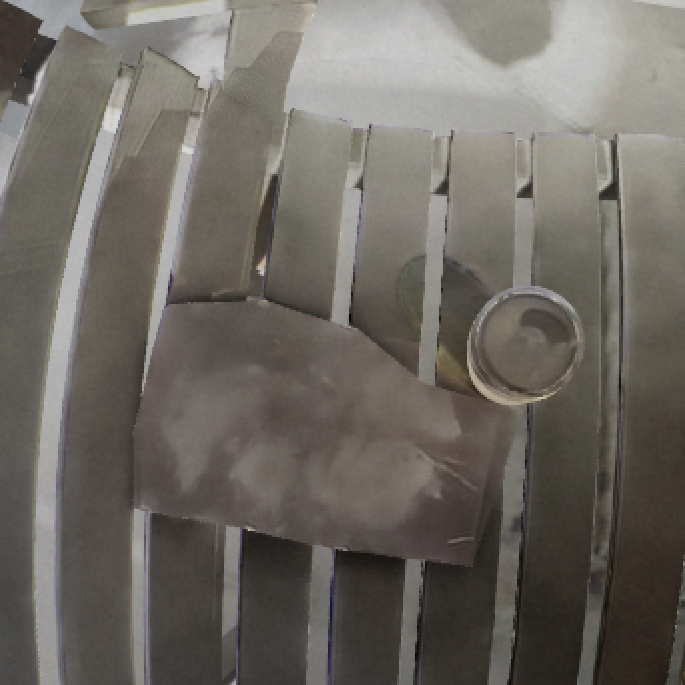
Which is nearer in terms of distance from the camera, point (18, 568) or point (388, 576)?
point (18, 568)

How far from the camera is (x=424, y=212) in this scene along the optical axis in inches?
15.34

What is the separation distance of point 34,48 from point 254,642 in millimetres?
406

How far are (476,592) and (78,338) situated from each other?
28.4 centimetres

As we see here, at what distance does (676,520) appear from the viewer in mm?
315

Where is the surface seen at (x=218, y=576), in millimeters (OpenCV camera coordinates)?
(-85, 154, 360)

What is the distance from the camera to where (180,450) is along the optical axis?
326mm

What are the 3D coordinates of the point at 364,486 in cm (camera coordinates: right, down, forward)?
(1.3, 9.0, 35.9)

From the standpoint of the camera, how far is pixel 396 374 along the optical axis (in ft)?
1.223

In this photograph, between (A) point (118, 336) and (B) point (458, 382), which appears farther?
(B) point (458, 382)

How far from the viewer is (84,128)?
1.011 feet

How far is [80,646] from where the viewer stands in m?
0.269

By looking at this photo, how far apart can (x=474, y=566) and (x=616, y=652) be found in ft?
0.379

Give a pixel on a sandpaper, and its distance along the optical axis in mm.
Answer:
(312, 438), 358 mm

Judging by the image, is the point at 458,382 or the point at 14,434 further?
the point at 458,382

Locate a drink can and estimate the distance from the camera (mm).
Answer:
[530,344], 269 mm

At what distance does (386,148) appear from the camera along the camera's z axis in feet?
1.308

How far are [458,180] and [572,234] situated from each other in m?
0.088

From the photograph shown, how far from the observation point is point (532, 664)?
332mm
